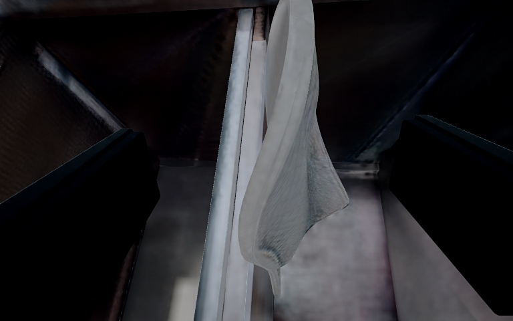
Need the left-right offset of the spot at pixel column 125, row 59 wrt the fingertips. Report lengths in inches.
7.2 inches left.

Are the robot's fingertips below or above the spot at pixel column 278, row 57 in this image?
Below.

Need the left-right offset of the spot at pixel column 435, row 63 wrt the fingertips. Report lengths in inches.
8.6 inches right.

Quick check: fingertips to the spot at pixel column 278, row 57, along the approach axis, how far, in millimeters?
Approximately 65 millimeters.

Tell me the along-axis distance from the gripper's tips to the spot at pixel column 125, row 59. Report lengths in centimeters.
Approximately 30.5 centimeters.

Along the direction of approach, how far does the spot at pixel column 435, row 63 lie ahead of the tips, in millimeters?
Approximately 272 millimeters.

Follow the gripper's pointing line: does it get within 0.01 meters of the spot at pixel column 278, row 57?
Nope.

